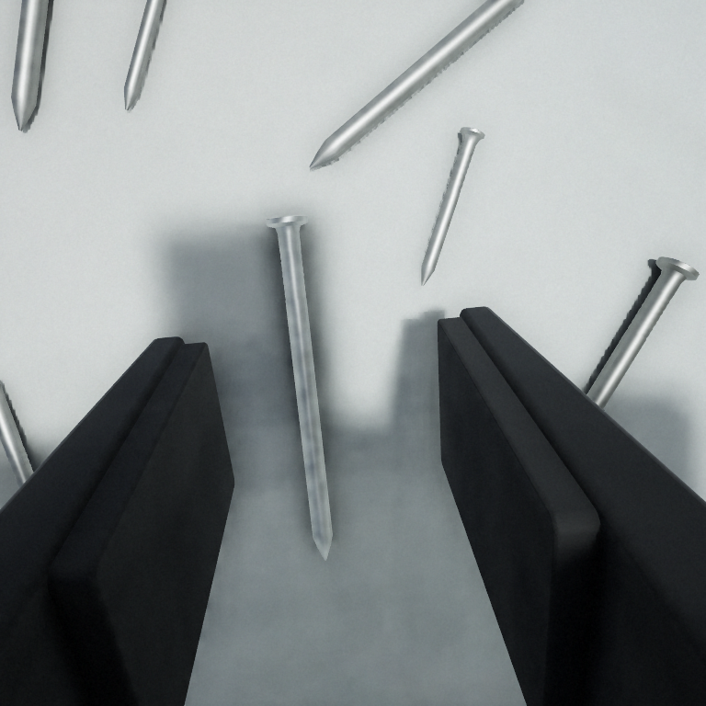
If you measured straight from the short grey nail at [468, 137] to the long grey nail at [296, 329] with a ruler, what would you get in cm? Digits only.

4.0

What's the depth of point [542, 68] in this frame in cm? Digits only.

9.1

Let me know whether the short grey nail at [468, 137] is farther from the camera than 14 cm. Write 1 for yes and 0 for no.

0

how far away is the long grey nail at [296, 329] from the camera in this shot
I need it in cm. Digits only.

9.1

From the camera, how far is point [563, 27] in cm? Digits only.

9.1

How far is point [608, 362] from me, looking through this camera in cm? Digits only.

9.5

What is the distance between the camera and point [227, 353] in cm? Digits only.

9.5

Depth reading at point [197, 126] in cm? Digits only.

9.1

